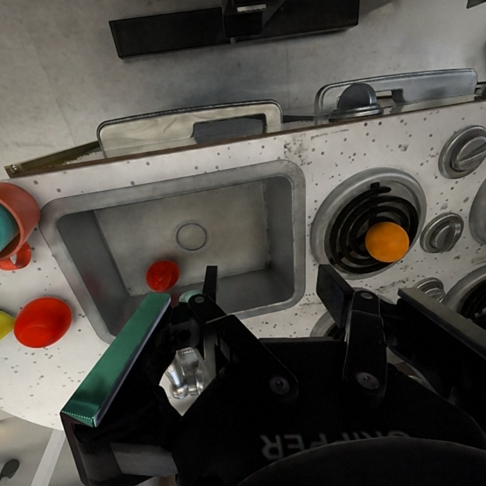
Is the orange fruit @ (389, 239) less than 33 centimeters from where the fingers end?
Yes
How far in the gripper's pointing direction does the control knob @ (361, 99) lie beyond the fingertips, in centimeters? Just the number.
15.0
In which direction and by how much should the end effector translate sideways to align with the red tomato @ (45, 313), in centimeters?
left by 19.8
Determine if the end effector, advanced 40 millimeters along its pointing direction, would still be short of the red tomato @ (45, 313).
Yes
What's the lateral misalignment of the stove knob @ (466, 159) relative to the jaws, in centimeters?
right by 21.4
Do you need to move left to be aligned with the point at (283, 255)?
No
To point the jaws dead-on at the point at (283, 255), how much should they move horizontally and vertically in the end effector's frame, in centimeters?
right by 4.5, then down by 5.0
